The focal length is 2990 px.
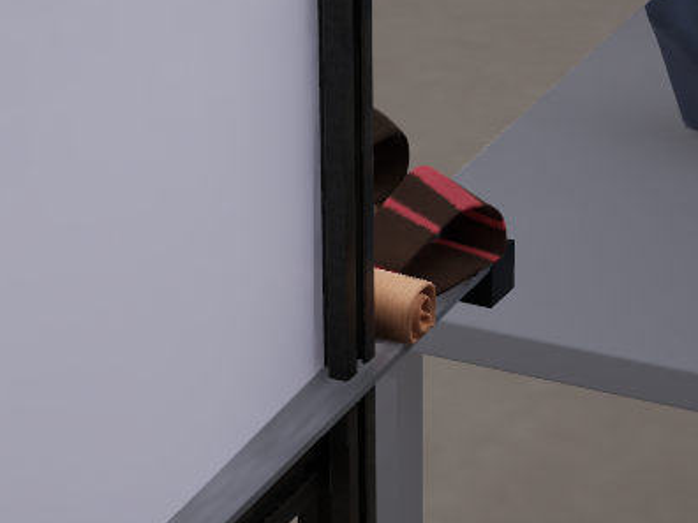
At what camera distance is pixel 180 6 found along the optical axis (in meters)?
1.328

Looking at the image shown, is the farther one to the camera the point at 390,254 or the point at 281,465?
the point at 390,254

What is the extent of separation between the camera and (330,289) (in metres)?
1.505

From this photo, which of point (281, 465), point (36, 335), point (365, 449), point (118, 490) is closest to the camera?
point (36, 335)

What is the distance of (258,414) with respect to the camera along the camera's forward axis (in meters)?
1.479

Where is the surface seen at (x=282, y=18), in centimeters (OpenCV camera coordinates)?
(-3.1, -11.6, 142.2)

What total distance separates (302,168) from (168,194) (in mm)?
135

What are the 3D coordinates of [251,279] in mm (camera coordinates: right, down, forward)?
(-47, 9, 1444)

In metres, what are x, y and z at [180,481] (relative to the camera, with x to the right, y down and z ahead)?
(-0.080, 0.104, 1.416)

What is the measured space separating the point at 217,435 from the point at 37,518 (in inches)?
6.45

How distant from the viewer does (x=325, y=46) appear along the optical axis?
1449 mm

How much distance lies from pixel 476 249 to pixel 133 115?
1.233ft

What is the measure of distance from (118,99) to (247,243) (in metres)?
0.161

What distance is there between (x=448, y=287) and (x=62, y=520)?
0.353 metres

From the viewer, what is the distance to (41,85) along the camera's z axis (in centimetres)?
123.3

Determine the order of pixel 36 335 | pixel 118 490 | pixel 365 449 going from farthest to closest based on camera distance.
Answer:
1. pixel 365 449
2. pixel 118 490
3. pixel 36 335

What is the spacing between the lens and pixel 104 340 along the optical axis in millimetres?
1323

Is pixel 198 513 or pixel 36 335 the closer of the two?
pixel 36 335

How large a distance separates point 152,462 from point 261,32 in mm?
208

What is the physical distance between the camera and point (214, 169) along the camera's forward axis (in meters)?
1.387

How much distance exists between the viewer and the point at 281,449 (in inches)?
57.74

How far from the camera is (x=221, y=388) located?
4.712 ft

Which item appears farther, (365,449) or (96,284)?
(365,449)
